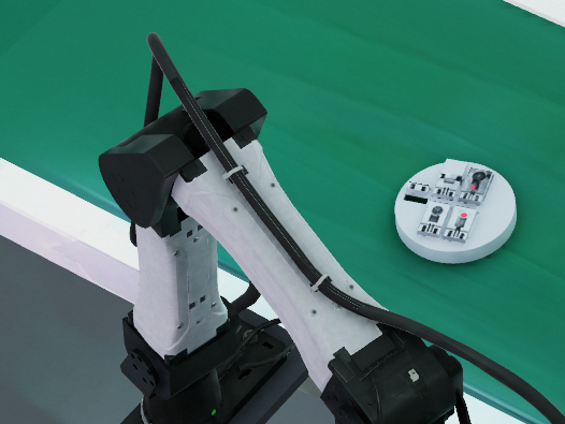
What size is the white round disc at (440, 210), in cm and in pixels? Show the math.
Physical size ~ 10.6 cm
Edge pixels: (395, 210), (516, 210)
Size in the image = 516 - 395 = 121 px
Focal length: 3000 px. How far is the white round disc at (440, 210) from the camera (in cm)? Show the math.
Depth = focal length * physical size / size in the image = 3000 * 10.6 / 121 = 262.8 cm
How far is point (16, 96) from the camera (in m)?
2.76
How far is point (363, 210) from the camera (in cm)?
264.0
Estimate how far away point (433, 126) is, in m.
2.69
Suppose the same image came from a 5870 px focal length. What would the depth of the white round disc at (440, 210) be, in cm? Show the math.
Depth = focal length * physical size / size in the image = 5870 * 10.6 / 121 = 514.2 cm
